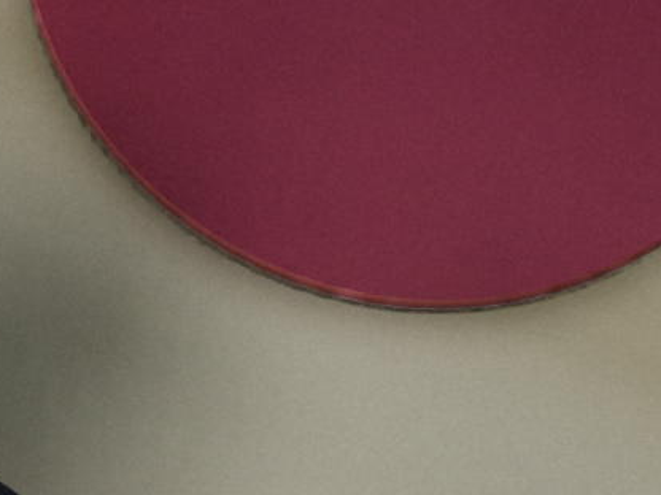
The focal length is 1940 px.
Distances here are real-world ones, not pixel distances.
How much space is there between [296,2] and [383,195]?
0.90 inches

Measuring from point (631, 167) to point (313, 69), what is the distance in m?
0.035

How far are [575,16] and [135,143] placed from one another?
0.160 feet

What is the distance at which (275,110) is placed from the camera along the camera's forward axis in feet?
0.673

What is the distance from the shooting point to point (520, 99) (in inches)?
8.10

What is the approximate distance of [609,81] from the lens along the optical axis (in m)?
0.206

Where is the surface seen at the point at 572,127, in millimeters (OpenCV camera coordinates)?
(26, -13, 206)

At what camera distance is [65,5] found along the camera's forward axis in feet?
0.676

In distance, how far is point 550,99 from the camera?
206 mm

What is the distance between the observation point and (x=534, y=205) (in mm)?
204

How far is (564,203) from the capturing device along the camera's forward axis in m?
0.204

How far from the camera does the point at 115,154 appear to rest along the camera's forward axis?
20.4 cm

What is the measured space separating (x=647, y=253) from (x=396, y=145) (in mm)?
29

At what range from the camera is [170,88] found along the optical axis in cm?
20.5

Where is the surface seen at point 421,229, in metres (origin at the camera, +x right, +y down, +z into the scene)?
(0.010, -0.002, 0.204)

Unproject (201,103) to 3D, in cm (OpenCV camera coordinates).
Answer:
(-1.4, -1.5, 20.5)
